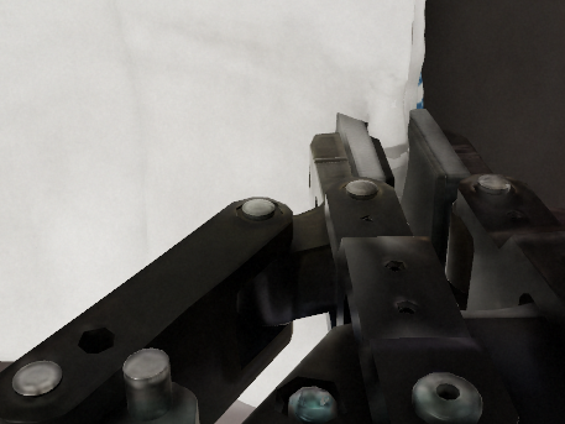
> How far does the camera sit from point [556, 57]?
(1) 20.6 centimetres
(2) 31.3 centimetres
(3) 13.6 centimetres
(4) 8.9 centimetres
1
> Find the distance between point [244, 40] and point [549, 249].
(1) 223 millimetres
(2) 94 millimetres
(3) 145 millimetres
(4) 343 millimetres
2
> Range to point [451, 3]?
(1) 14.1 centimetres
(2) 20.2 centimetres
2
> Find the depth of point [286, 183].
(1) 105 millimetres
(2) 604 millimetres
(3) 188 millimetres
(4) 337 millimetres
3
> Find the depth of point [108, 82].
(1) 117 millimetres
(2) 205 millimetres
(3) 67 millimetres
2
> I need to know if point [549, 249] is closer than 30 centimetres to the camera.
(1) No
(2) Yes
2
